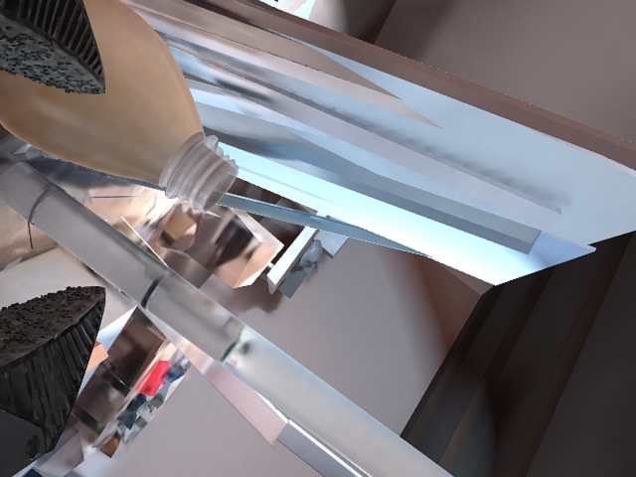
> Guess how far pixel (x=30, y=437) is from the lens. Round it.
14 cm
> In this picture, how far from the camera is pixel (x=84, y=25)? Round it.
17 cm
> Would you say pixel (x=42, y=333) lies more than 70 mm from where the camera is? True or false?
true
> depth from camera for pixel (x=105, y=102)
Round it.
30 cm
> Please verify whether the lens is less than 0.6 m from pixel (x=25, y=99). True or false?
true
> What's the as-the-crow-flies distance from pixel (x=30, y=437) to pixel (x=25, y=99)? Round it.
20 cm
